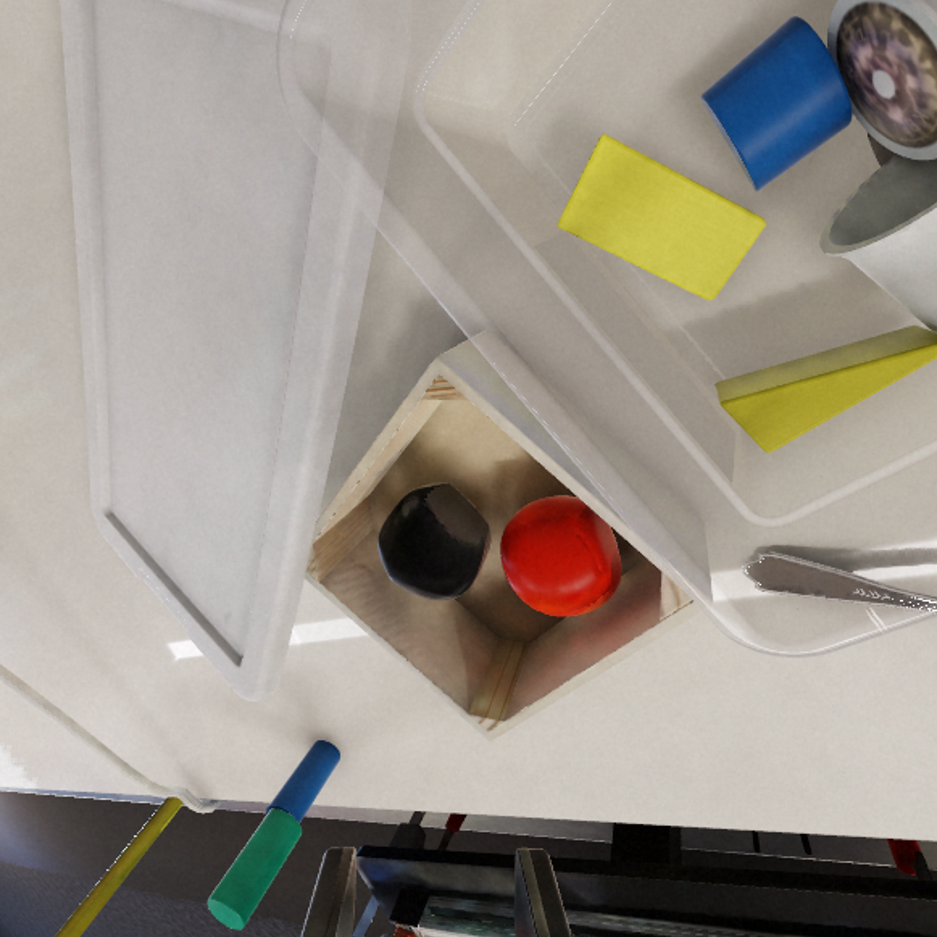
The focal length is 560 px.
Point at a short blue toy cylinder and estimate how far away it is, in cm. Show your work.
Position in the image: (766, 123)
Edge pixels: (745, 56), (814, 150)
Size in pixels = √((814 − 745)² + (150 − 56)²) = 117 px
True size ≈ 3.6 cm
Depth = focal length × true size ÷ size in pixels = 560 × 3.6 ÷ 117 = 17.2 cm
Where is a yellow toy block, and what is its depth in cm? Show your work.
Position in the image: (679, 234)
Edge pixels: (579, 179), (741, 260)
Size in pixels = √((741 − 579)² + (260 − 179)²) = 181 px
True size ≈ 6.6 cm
Depth = focal length × true size ÷ size in pixels = 560 × 6.6 ÷ 181 = 20.4 cm
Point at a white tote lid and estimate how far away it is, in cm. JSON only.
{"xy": [171, 128], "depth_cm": 23.1}
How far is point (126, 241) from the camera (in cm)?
27.9
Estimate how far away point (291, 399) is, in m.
0.222
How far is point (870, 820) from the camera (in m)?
0.286
